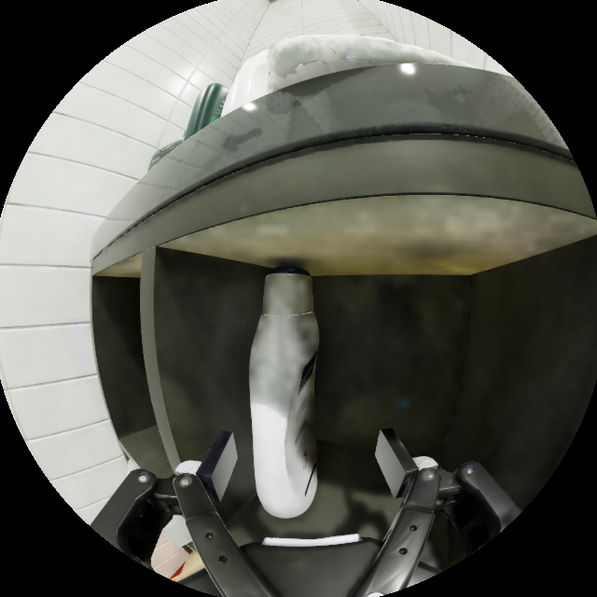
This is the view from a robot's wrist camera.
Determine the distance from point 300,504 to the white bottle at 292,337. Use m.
Looks like 0.150 metres.
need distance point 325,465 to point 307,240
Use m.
Close to 0.256 metres.
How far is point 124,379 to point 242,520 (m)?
0.231 metres
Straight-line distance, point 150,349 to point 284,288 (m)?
Roughly 0.085 metres.
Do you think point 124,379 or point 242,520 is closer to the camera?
Point 242,520 is nearer.
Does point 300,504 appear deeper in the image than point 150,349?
yes
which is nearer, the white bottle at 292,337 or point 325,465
The nearer one is the white bottle at 292,337.
